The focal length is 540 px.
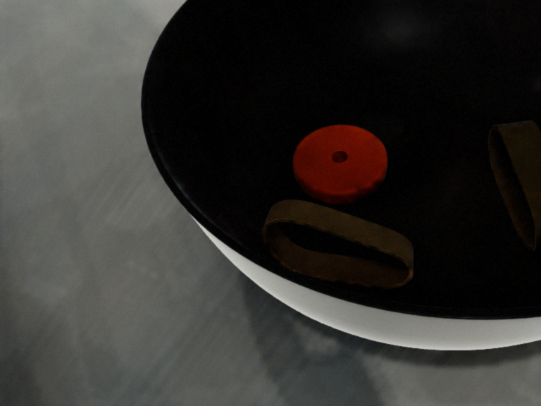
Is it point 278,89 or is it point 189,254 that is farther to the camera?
point 278,89

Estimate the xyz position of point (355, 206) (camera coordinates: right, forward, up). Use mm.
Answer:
(32, 201, -1)

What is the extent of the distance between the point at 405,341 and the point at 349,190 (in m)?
0.078

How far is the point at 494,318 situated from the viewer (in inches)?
4.05

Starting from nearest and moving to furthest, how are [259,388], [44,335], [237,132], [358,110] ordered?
1. [259,388]
2. [44,335]
3. [237,132]
4. [358,110]

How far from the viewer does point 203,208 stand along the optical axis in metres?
0.165

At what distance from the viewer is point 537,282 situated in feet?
0.553

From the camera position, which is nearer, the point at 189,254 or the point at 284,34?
the point at 189,254

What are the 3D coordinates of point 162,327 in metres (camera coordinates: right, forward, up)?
(-0.037, 0.185, -0.043)

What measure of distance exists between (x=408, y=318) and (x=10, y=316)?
0.496 feet

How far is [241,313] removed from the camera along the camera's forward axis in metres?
0.184

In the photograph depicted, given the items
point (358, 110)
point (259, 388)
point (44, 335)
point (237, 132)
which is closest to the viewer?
point (259, 388)

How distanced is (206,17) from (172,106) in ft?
0.134

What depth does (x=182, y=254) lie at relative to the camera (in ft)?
0.664

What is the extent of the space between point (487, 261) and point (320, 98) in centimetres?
9.8

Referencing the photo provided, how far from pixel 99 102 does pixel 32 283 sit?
0.331ft

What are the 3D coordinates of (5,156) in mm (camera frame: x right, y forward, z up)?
(-123, 249, 22)

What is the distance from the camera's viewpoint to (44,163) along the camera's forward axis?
24.3 centimetres

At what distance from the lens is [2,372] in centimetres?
18.2

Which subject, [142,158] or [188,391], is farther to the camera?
[142,158]

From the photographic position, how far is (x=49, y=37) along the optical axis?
0.306 meters

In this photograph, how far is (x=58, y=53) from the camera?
0.295m

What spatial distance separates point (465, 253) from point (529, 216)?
0.089ft
